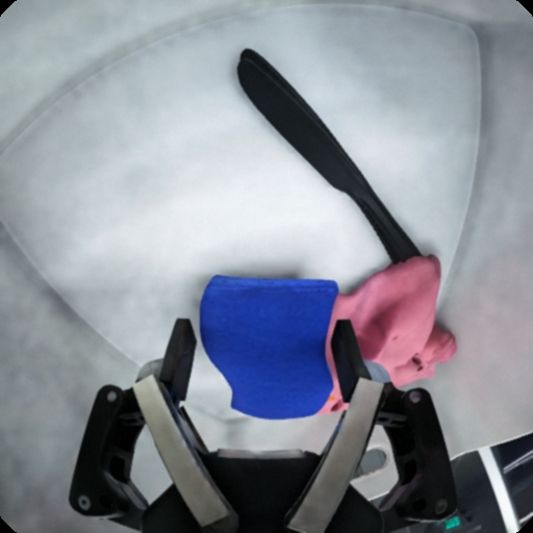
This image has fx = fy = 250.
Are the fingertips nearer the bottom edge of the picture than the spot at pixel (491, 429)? no
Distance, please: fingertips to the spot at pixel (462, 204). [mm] 148 millimetres
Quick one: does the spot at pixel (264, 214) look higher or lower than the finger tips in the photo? higher
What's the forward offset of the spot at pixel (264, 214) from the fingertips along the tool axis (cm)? 0.8 centimetres
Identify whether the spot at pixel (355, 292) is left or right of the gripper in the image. right
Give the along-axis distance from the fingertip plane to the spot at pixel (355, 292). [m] 0.017 metres
